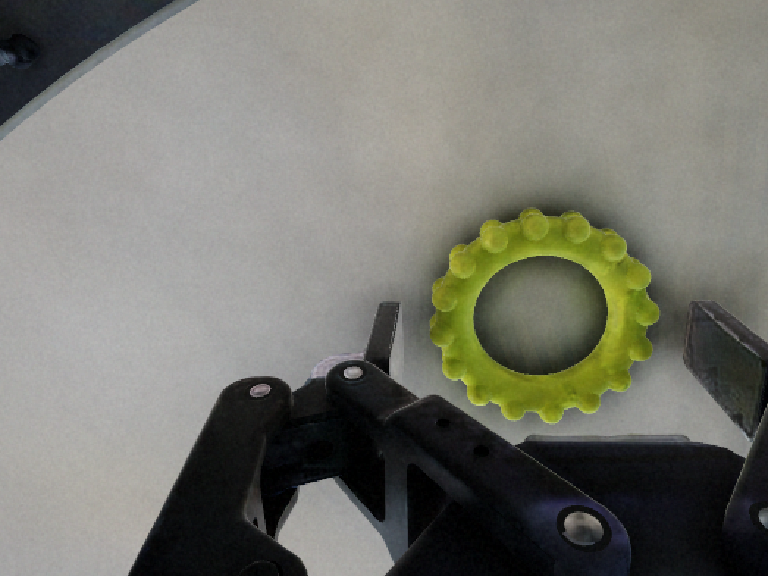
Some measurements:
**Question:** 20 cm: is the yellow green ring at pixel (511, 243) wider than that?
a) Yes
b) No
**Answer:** b

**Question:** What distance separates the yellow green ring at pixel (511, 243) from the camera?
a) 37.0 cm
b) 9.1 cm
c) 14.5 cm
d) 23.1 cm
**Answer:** c

